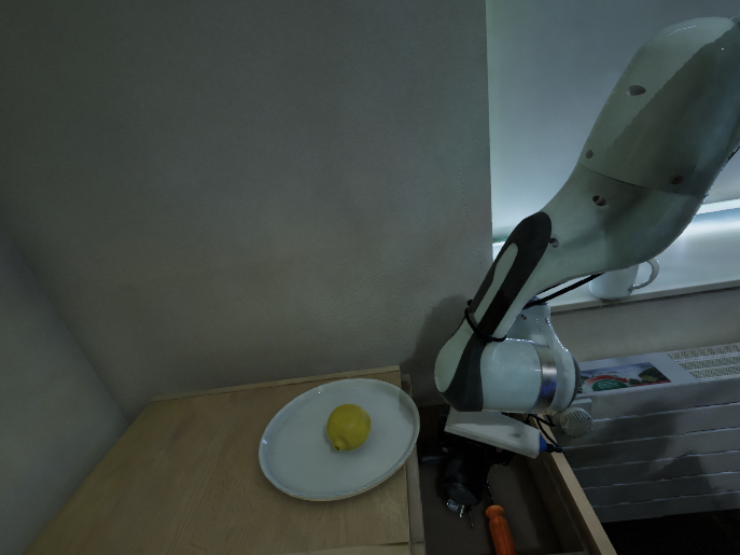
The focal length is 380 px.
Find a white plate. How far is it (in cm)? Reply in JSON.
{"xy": [288, 443], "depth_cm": 62.3}
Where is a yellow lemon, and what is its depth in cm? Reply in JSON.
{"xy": [349, 424], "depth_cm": 56.3}
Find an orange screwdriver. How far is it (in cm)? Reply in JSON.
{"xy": [502, 541], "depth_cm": 58.0}
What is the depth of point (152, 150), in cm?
68.0
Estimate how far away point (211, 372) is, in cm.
90.9
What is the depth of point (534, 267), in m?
0.361
